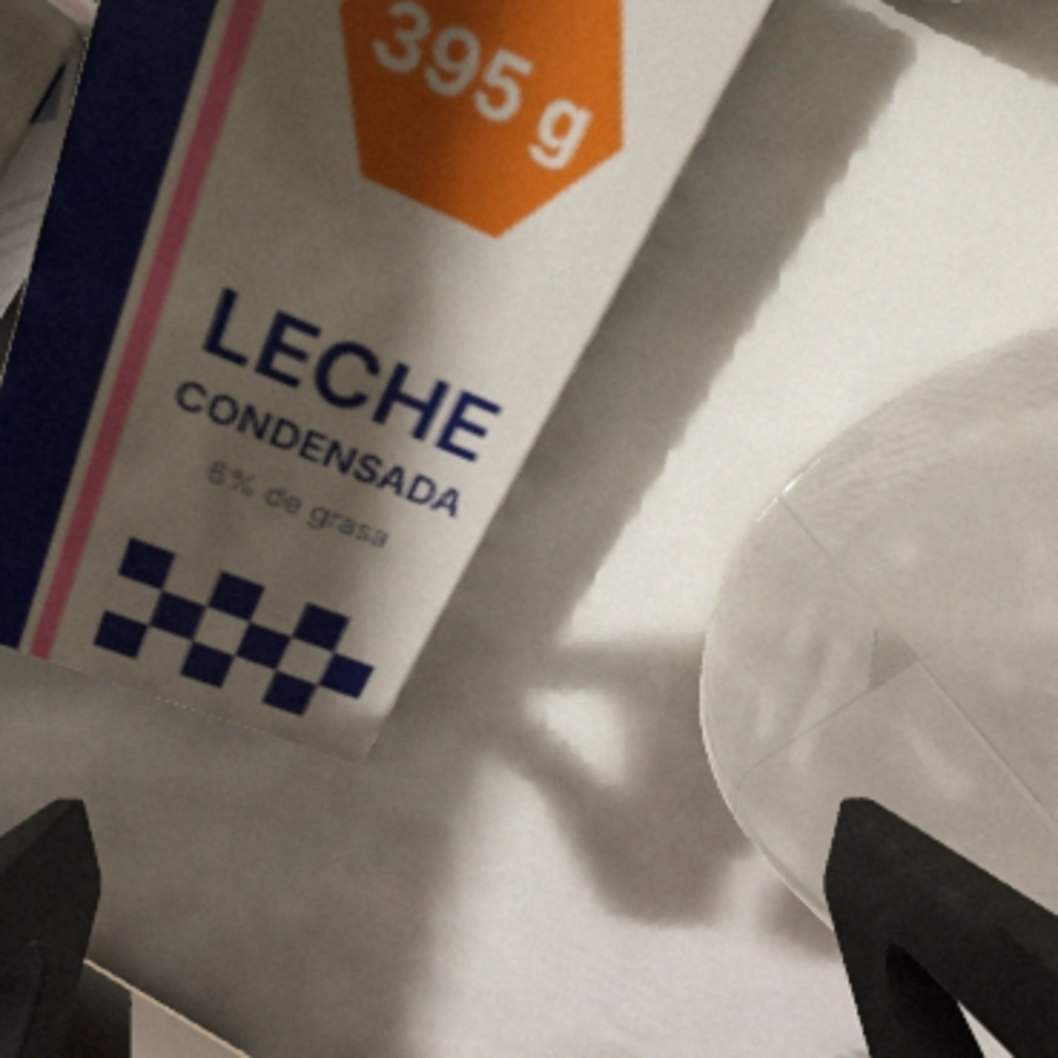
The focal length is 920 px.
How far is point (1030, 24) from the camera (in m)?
0.127
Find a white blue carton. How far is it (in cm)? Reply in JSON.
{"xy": [253, 474], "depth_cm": 11.3}
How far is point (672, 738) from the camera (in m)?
0.182
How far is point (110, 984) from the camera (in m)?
0.206
